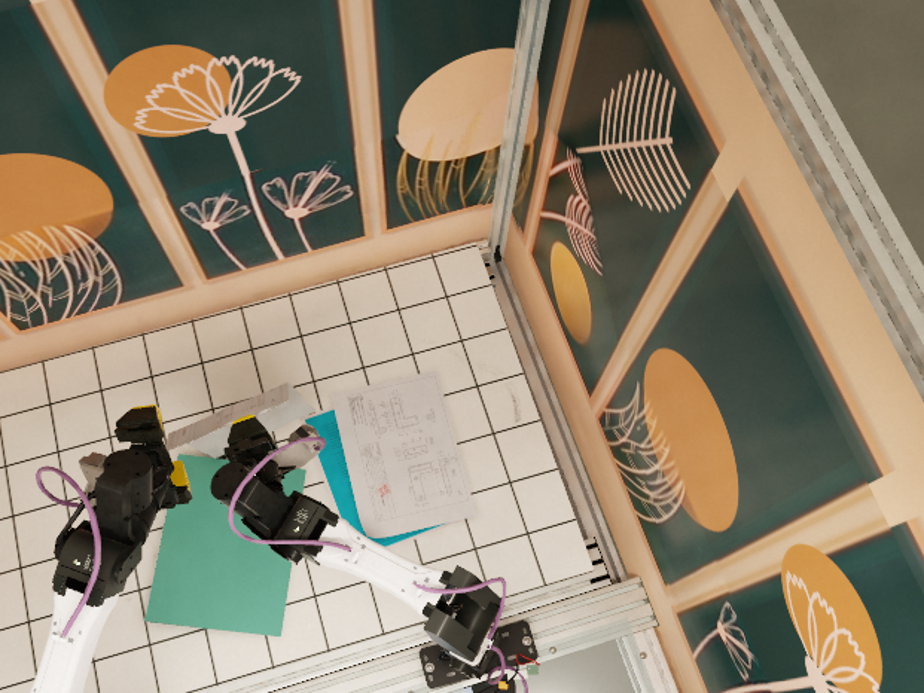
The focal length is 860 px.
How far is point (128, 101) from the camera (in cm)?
115.4
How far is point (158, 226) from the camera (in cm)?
142.5
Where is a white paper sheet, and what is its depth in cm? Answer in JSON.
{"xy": [386, 443], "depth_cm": 162.6}
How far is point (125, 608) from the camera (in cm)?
154.0
